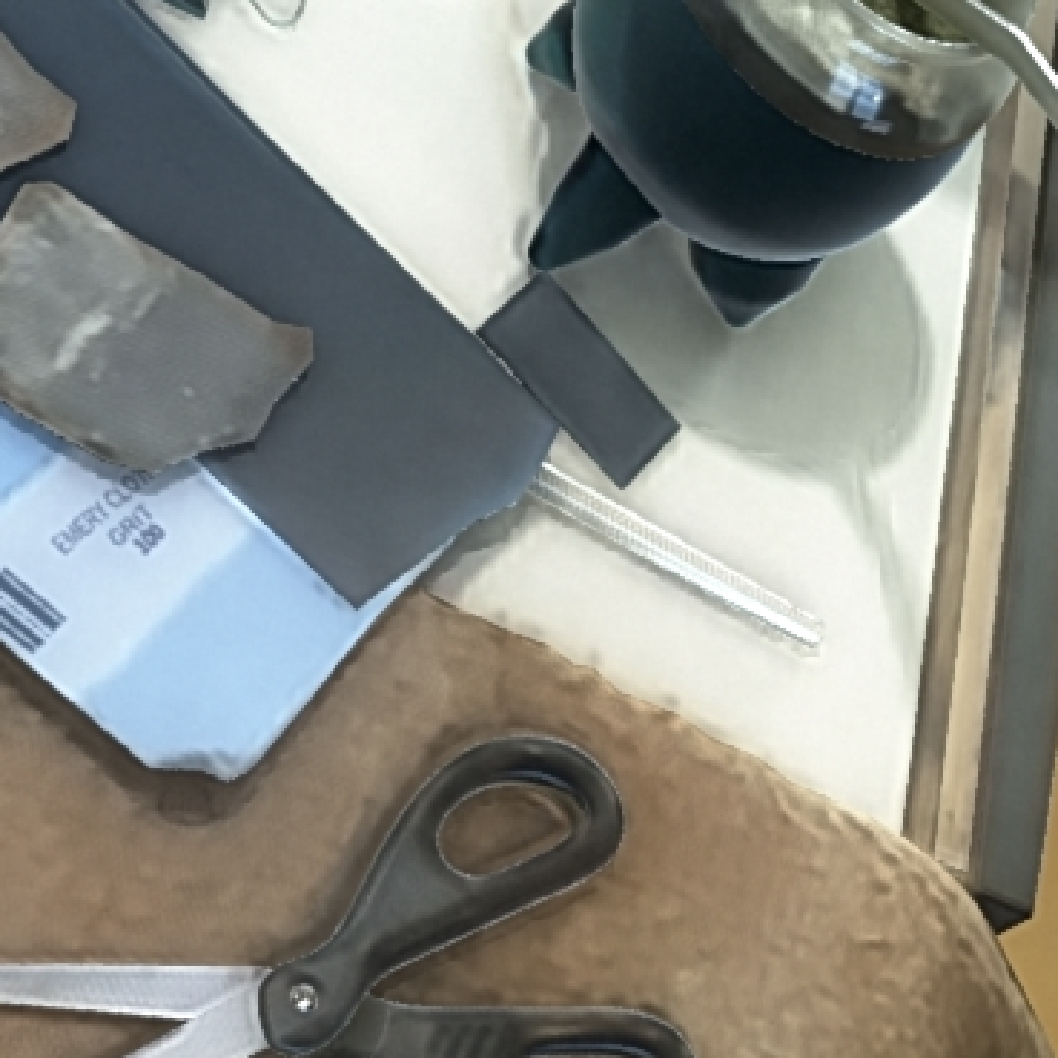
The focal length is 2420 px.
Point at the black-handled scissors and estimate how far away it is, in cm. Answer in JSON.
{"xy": [285, 1004], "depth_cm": 46.8}
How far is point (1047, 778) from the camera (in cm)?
66.3
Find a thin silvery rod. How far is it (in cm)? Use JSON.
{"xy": [789, 620], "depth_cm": 57.4}
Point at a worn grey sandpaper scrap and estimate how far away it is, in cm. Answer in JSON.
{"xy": [176, 377], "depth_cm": 50.0}
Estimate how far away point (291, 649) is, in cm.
49.5
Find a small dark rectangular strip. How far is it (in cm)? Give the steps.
Position in the image: (623, 405)
Opposite edges: (508, 298), (650, 458)
Size in pixels = √((650 - 508)² + (458 - 298)²) = 214 px
Actual size ≈ 5.0 cm
Distance = focal length × actual size / size in pixels = 2420 × 5.0 / 214 = 56.5 cm
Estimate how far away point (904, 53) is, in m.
0.50
